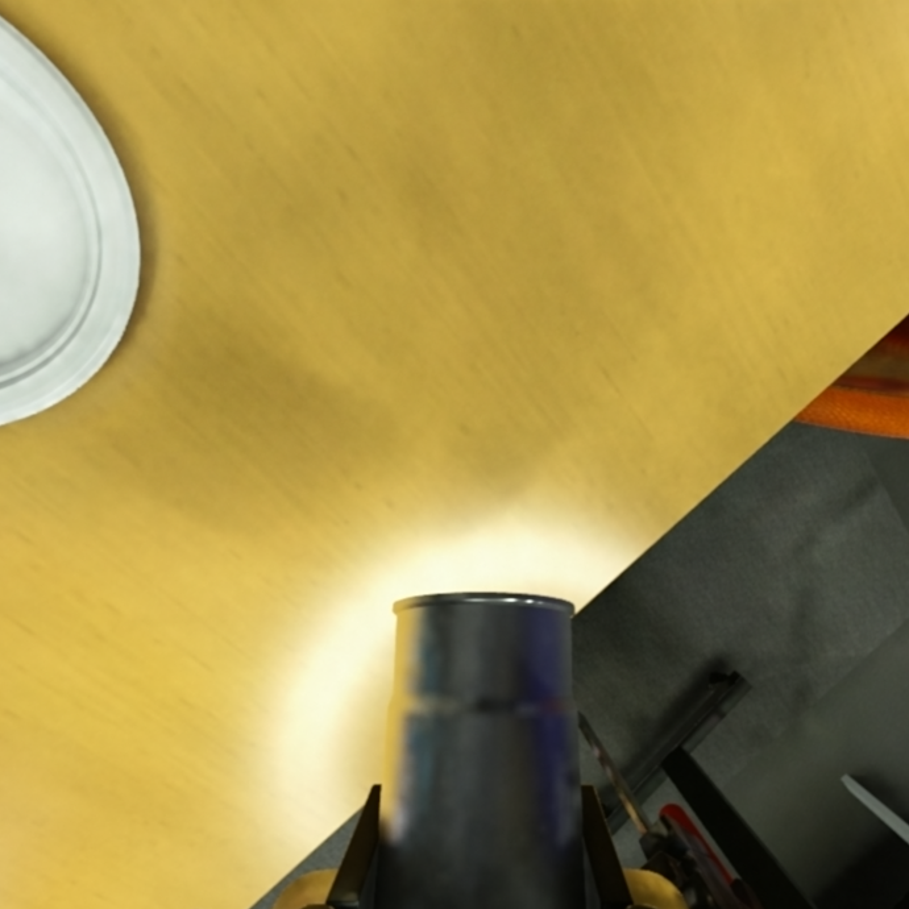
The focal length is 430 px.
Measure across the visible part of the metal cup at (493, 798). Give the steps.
True size: about 5.0 cm
Endpoints: (381, 798), (580, 798)
Size in the image = 580 - 381 = 199 px
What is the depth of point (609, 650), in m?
1.18
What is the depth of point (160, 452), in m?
0.22
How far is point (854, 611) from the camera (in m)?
1.32
